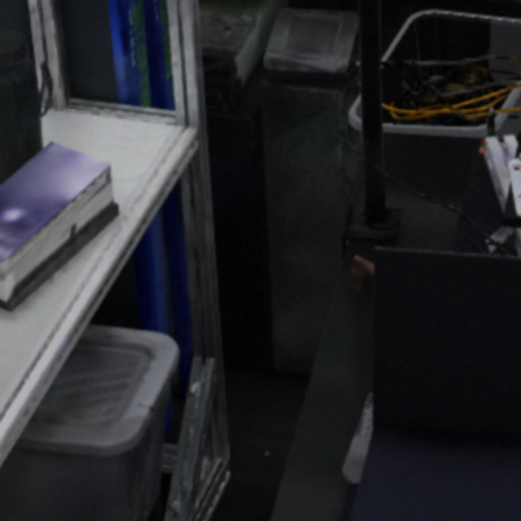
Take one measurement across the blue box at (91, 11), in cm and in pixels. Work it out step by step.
Physical span ≈ 13.1 cm
Edges: (60, 13), (142, 8)
Apparent span = √((142 - 60)² + (13 - 8)²) = 82 px
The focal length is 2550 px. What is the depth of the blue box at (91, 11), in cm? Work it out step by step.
Depth = focal length · physical span / apparent span = 2550 · 13.1 / 82 = 407.4 cm
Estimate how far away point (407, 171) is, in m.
3.82
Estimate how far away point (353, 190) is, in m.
4.52
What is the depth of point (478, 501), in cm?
310.7
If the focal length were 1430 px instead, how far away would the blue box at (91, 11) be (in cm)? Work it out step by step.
Depth = focal length · physical span / apparent span = 1430 · 13.1 / 82 = 228.5 cm
